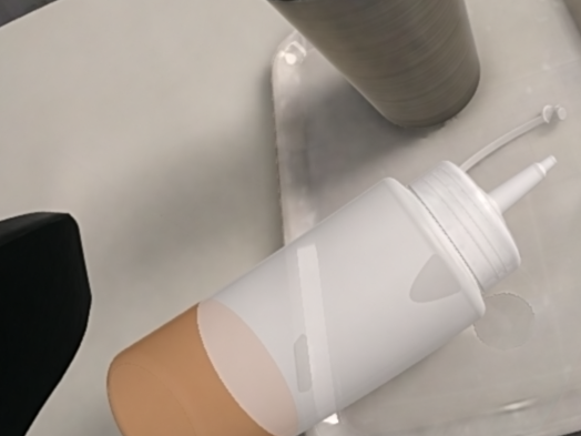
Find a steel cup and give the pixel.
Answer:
[364,7]

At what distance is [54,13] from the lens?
0.544m

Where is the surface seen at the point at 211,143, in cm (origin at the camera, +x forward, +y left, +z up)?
(36.2, 5.0, 4.6)

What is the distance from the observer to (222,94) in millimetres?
373

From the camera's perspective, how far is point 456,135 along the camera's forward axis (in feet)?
0.907

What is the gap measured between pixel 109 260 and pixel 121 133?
0.097m

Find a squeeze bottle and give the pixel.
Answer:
(192, 413)

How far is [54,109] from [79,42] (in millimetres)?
70

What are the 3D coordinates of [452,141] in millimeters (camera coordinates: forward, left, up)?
(276, -80, 37)

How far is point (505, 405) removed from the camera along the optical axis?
22.4 centimetres

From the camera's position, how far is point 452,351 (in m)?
0.243

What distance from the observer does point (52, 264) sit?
86 mm

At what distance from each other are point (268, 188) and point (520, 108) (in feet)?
0.472

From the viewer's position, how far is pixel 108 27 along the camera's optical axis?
478 millimetres

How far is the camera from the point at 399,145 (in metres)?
0.290
